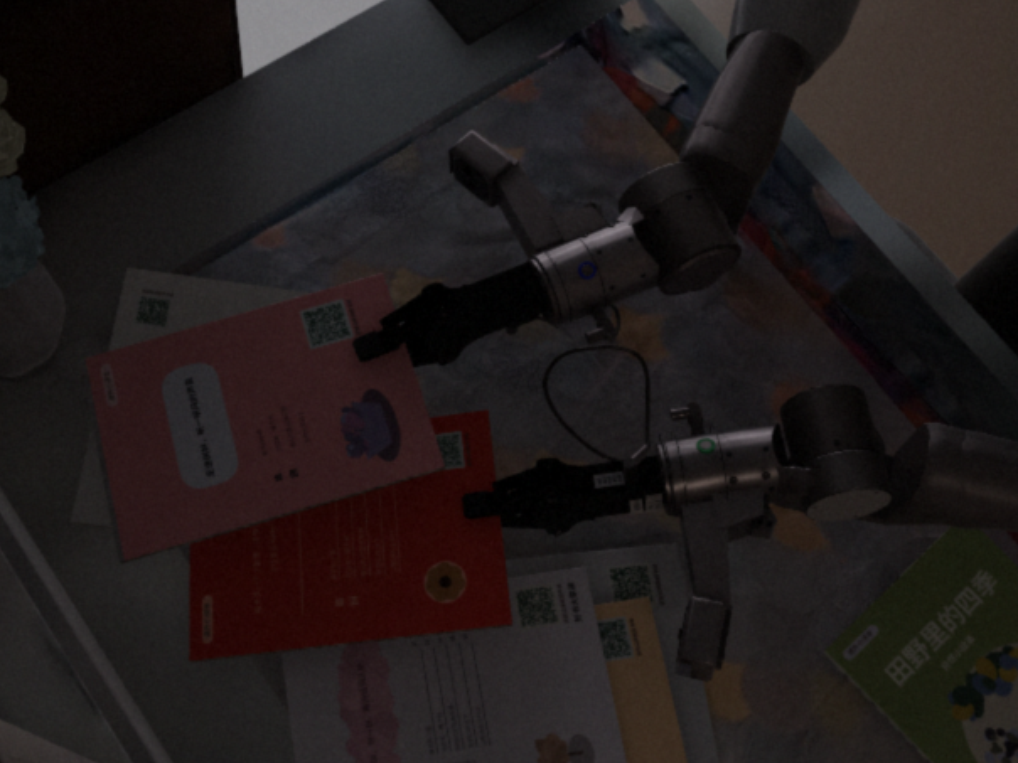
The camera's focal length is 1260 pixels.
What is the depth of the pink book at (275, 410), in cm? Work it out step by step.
Actual size: about 23.9 cm
Endpoints: (104, 460), (414, 370)
Size in the image = sqrt((414 - 104)^2 + (460 - 370)^2) = 323 px
Distance = focal length * actual size / size in the image = 1260 * 23.9 / 323 = 93.2 cm
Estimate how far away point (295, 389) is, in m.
0.94
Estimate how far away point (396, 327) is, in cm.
93.1
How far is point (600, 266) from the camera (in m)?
0.94
